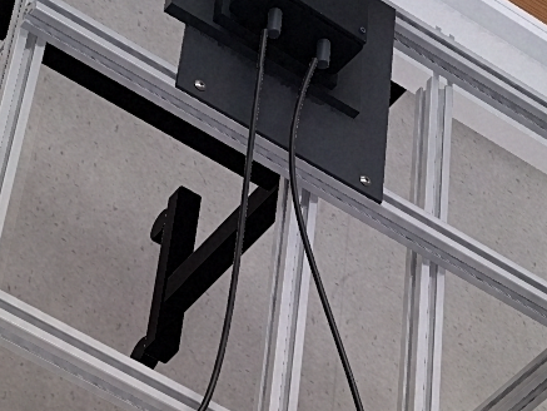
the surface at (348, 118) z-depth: 5.4 ft
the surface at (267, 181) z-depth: 7.8 ft
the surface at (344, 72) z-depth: 5.5 ft
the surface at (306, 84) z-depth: 5.2 ft
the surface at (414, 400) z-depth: 5.1 ft
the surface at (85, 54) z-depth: 5.1 ft
